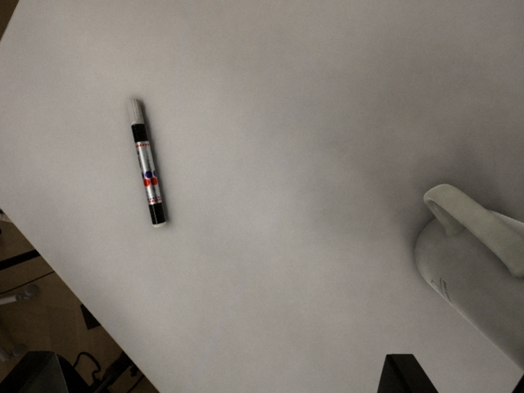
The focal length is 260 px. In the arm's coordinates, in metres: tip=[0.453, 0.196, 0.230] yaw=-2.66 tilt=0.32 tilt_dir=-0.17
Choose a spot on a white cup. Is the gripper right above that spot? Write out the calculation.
White cup: at (493, 283)
Going straight down, the gripper lands at: (285, 210)
Gap right in the image ≈ 0.129 m
Gap up in the image ≈ -0.015 m
Image right, in the arm's axes = (cos(yaw), sin(yaw)) = (cos(-2.66), sin(-2.66)) = (-0.886, -0.463)
Image up, in the arm's axes = (-sin(yaw), cos(yaw)) = (0.463, -0.886)
Move = gap right × image right + gap up × image up = 0.129 × (-0.886, -0.463) + (-0.015) × (0.463, -0.886) = (-0.121, -0.046) m
Target = tip + move = (0.453, 0.196) + (-0.121, -0.046) = (0.332, 0.150) m
Length of the move = √((-0.121)² + (-0.046)²) = 0.129 m
Lined up (within 0.02 m)? 0.129 ≥ 0.02, so no
